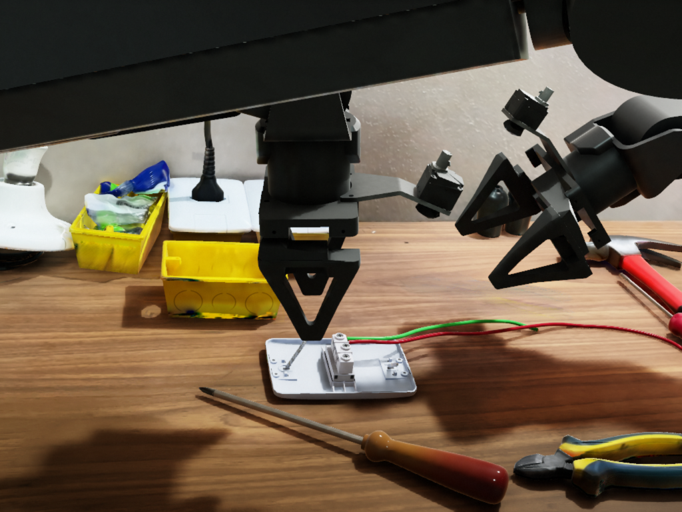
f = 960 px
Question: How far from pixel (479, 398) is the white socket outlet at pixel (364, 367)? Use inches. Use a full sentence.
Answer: The estimated distance from pixel (479, 398) to the white socket outlet at pixel (364, 367) is 4.0 inches.

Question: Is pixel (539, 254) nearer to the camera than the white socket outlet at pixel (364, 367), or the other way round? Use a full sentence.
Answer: Of the white socket outlet at pixel (364, 367) and pixel (539, 254), the one in front from the camera's view is the white socket outlet at pixel (364, 367).

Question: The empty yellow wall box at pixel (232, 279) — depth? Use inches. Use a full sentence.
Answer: The z-distance from the camera to the empty yellow wall box at pixel (232, 279) is 33.9 inches.

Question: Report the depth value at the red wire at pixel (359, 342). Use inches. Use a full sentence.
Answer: The camera is separated from the red wire at pixel (359, 342) by 32.7 inches.

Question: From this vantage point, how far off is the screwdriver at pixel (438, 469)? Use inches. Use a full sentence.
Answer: Looking through the camera, the screwdriver at pixel (438, 469) is about 27.6 inches away.

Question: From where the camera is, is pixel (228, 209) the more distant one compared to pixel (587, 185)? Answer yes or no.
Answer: yes

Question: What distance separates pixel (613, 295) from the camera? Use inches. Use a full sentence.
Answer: By my estimate, pixel (613, 295) is 39.9 inches from the camera.

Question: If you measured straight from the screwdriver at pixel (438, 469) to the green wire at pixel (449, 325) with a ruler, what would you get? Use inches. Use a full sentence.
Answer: The screwdriver at pixel (438, 469) and the green wire at pixel (449, 325) are 8.3 inches apart.

